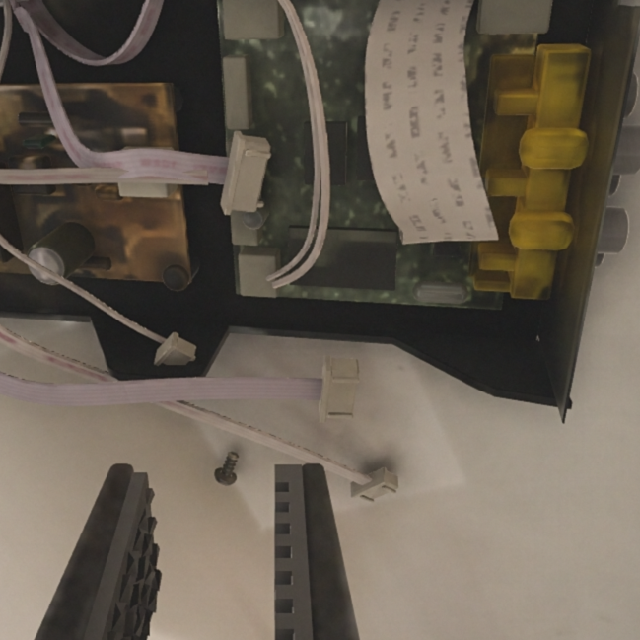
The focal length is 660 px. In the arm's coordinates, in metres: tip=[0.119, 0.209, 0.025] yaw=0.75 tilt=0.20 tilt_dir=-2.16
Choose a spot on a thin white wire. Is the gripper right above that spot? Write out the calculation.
Thin white wire: at (173, 350)
Where the gripper would land: (289, 330)
Gap right in the picture ≈ -0.020 m
Gap up in the picture ≈ 0.008 m (as if seen from straight overhead; perspective puts the point's pixel below the landing spot)
Picture right, in the arm's axes = (cos(yaw), sin(yaw)) = (cos(0.75), sin(0.75)) = (0.732, 0.682)
Picture up, in the arm's axes = (-sin(yaw), cos(yaw)) = (-0.682, 0.732)
Move = gap right × picture right + gap up × picture up = -0.020 × (0.732, 0.682) + 0.008 × (-0.682, 0.732) = (-0.020, -0.008) m
Target = tip + move = (0.119, 0.209) + (-0.020, -0.008) = (0.099, 0.201) m
Length of the move = √((-0.020)² + (-0.008)²) = 0.022 m
Lined up (within 0.02 m)? 0.022 ≥ 0.02, so no
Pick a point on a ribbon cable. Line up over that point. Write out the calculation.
Ribbon cable: at (250, 164)
Where the gripper would land: (289, 330)
Gap right in the picture ≈ -0.003 m
Gap up in the picture ≈ 0.047 m
Picture right, in the arm's axes = (cos(yaw), sin(yaw)) = (cos(0.75), sin(0.75)) = (0.732, 0.682)
Picture up, in the arm's axes = (-sin(yaw), cos(yaw)) = (-0.682, 0.732)
Move = gap right × picture right + gap up × picture up = -0.003 × (0.732, 0.682) + 0.047 × (-0.682, 0.732) = (-0.034, 0.032) m
Target = tip + move = (0.119, 0.209) + (-0.034, 0.032) = (0.085, 0.241) m
Length of the move = √((-0.034)² + 0.032²) = 0.047 m
Lined up before the move (within 0.02 m)? 0.047 ≥ 0.02, so no
